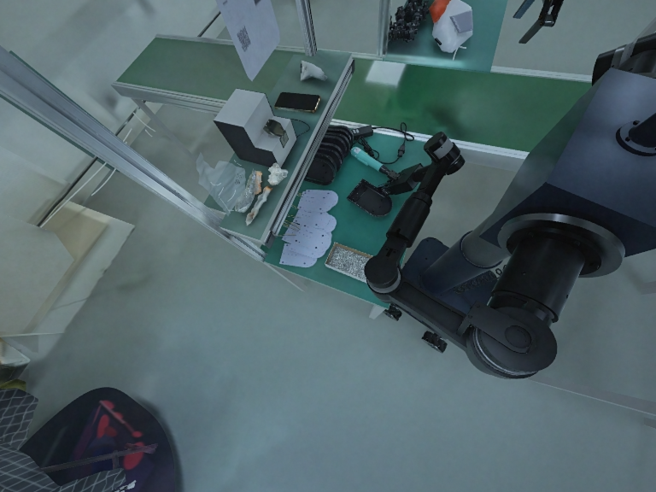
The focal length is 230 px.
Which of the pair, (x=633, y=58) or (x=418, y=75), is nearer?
(x=633, y=58)

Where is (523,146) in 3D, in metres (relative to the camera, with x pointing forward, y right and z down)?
(1.024, 0.870, -0.443)

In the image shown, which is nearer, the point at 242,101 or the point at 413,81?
the point at 242,101

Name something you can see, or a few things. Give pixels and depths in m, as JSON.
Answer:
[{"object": "white circuit board", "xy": [313, 240], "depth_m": 0.973}, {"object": "black housing", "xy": [365, 190], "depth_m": 1.014}, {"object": "black phone", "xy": [300, 103], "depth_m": 0.774}, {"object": "teal electric screwdriver", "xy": [370, 160], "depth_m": 1.047}, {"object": "white black blocky machine", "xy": [249, 112], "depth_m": 0.590}]

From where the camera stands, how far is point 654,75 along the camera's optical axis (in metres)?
0.430

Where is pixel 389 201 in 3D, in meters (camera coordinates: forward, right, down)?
(0.970, 0.261, -0.189)

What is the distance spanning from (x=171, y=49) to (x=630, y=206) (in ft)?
8.027

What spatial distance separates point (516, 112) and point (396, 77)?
0.622 meters

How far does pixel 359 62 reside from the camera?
4.437 ft

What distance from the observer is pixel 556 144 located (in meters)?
0.445

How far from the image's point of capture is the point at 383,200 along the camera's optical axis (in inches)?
38.68

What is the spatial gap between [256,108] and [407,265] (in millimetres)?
1195

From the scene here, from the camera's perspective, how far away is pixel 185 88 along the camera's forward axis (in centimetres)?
146.9

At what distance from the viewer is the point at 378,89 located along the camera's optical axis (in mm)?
1257

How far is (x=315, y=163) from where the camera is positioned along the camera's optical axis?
1037mm

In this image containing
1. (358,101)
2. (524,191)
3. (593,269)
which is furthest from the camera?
(358,101)

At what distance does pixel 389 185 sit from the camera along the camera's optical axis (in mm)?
839

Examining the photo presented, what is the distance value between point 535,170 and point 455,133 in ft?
2.476
